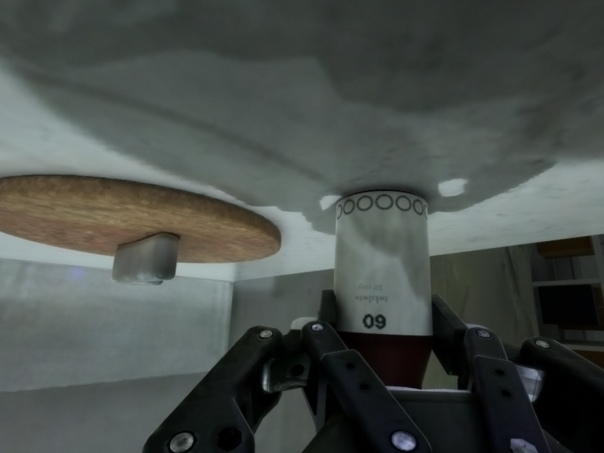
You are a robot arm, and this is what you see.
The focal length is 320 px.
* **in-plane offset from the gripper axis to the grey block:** 6.2 inches left and 0.2 inches up
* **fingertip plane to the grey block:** 1.9 inches
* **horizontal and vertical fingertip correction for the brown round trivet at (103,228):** 6.4 inches left and 1.4 inches up
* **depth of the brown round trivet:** 7.7 inches
